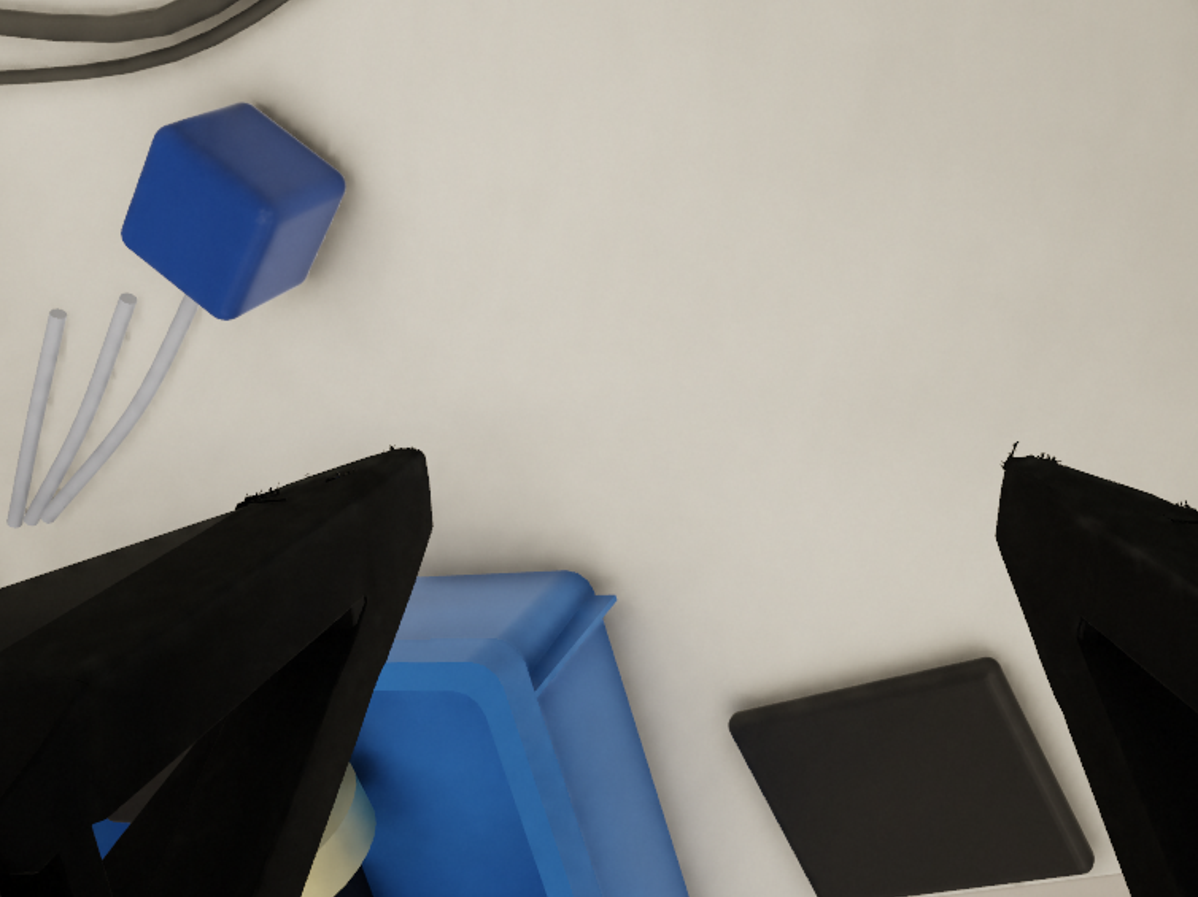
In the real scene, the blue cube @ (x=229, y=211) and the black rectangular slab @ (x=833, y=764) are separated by 9.4 in, point to point.
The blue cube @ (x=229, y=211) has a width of 2.4 in.
